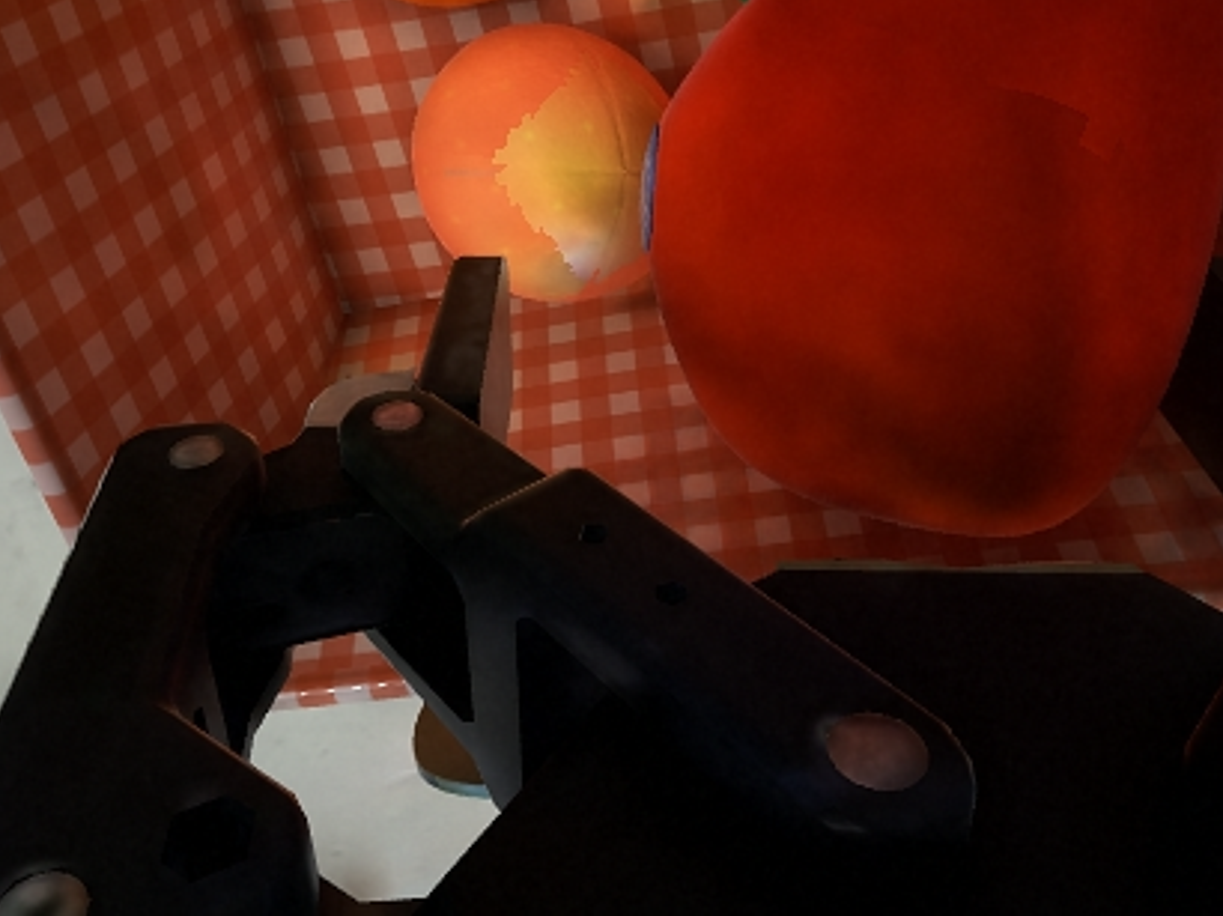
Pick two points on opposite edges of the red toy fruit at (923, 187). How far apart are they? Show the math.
Real size ≈ 6.4 cm
Opposite edges: (653, 133), (1213, 245)
Size in the image = √((1213 - 653)² + (245 - 133)²) = 571 px
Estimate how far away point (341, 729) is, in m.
0.317
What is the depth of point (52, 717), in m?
0.082
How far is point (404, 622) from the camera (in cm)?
11.9
